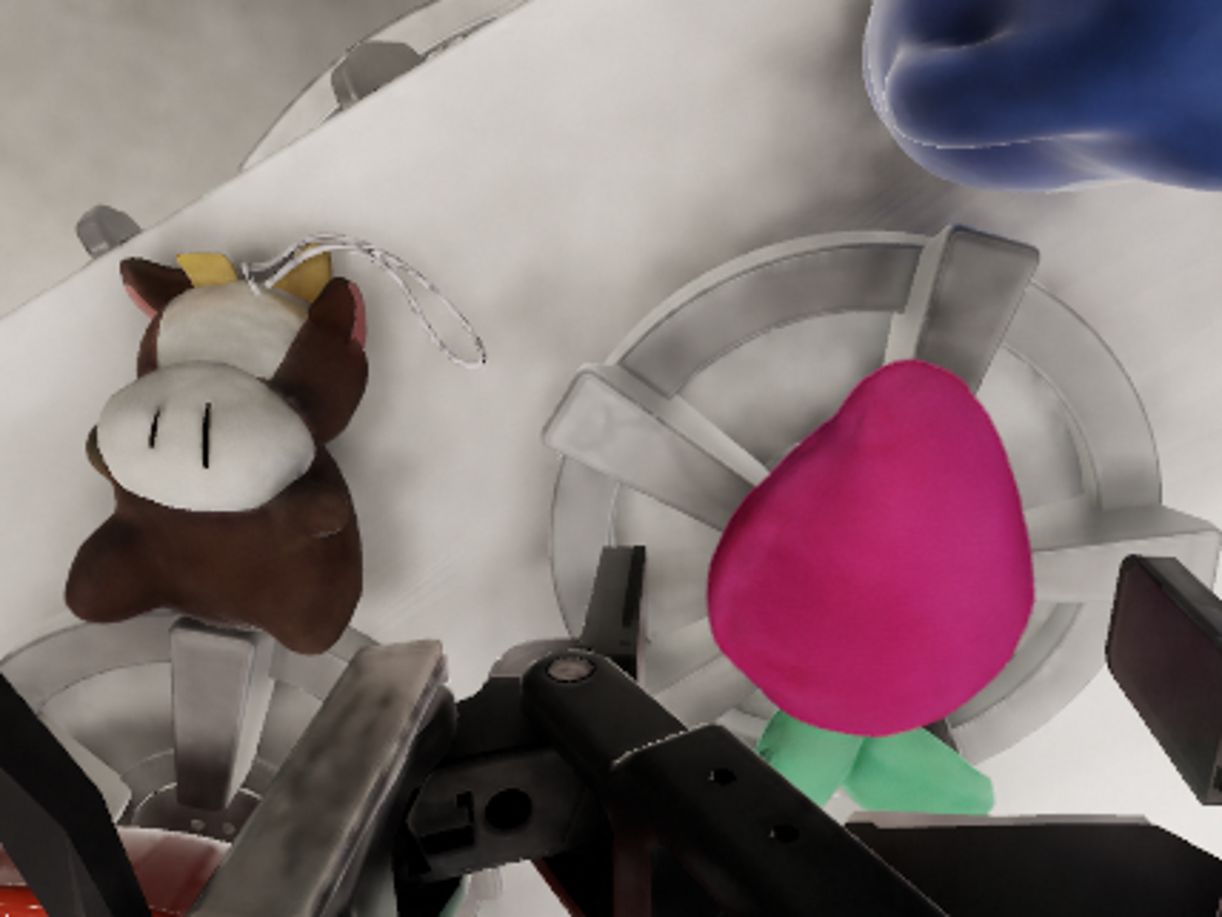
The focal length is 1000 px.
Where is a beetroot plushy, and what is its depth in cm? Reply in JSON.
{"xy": [903, 621], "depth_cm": 16.6}
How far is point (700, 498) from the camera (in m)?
0.194
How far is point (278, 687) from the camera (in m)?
0.235
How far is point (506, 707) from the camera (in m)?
0.119
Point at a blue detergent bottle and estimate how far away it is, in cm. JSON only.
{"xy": [1174, 24], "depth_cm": 9.3}
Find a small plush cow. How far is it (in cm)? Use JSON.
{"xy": [218, 444], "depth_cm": 17.3}
